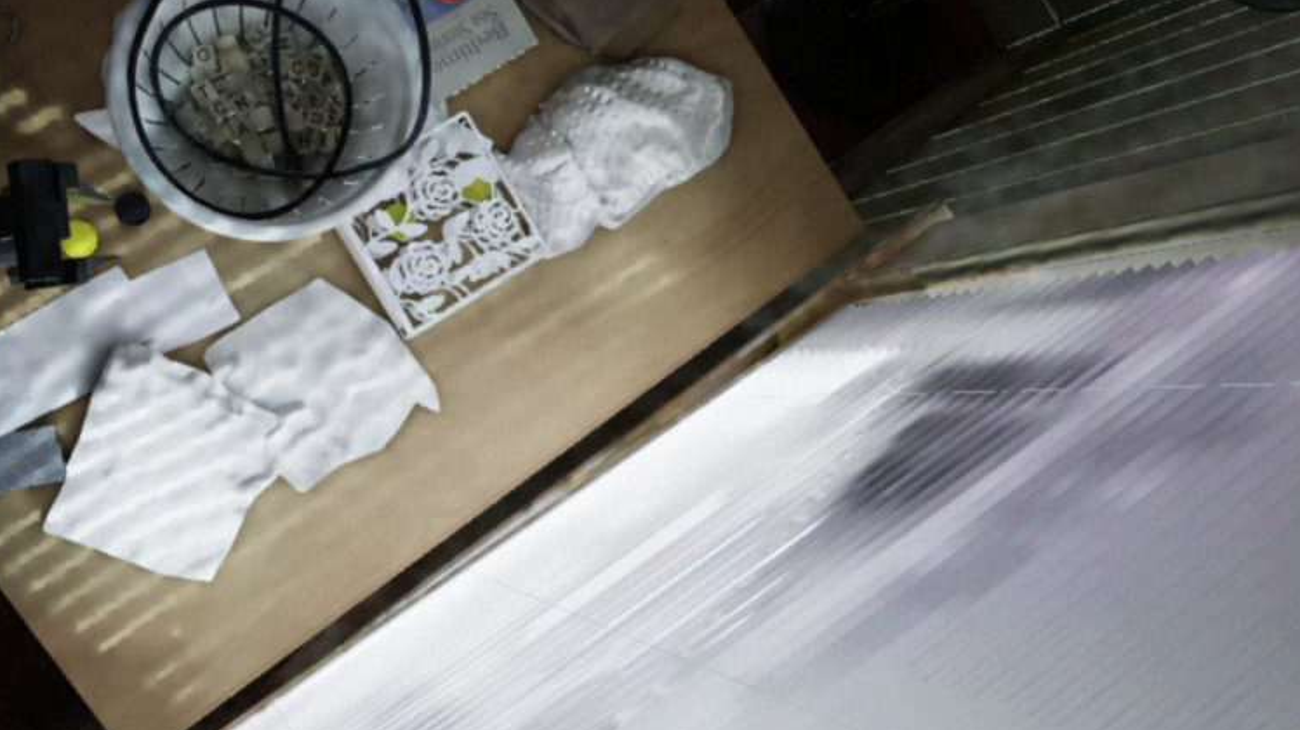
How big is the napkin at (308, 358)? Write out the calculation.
Actual size: about 16.6 cm
Edge pixels: (273, 305), (371, 453)
Size in the image = sqrt((371 - 273)^2 + (453 - 305)^2) = 178 px
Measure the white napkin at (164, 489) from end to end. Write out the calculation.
Actual size: about 18.4 cm
Edge pixels: (137, 564), (208, 374)
Size in the image = sqrt((208 - 137)^2 + (564 - 374)^2) = 203 px
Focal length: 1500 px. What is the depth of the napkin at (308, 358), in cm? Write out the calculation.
Distance from the camera = focal length * actual size / size in the image = 1500 * 16.6 / 178 = 139.9 cm
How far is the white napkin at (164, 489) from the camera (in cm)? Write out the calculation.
Distance from the camera = focal length * actual size / size in the image = 1500 * 18.4 / 203 = 136.0 cm
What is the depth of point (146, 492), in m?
1.359
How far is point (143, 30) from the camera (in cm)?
121.6
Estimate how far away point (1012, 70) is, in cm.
227.5
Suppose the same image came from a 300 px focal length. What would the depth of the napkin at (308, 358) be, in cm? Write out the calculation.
Distance from the camera = focal length * actual size / size in the image = 300 * 16.6 / 178 = 28.0 cm
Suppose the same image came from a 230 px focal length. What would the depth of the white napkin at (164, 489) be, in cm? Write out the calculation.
Distance from the camera = focal length * actual size / size in the image = 230 * 18.4 / 203 = 20.8 cm
